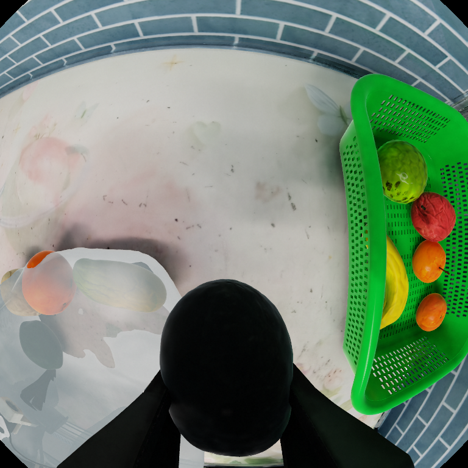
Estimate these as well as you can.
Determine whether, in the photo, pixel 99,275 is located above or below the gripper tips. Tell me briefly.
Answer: In the photo, pixel 99,275 is above the gripper tips.
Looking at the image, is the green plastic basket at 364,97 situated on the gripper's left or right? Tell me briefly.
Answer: From what I can see, right.
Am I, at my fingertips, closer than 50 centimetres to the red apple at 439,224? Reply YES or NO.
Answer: YES
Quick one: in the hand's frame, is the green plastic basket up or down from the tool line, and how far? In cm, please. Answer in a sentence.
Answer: Shift 14.9 centimetres up to line up.
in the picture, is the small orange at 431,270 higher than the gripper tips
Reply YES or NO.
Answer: YES.
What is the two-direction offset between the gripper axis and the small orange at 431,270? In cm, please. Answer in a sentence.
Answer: Go 27.4 centimetres right and 2.9 centimetres down.
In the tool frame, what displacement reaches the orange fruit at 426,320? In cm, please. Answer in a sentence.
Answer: It's 28.7 centimetres right, 10.3 centimetres down and 7.3 centimetres forward in the gripper's frame.
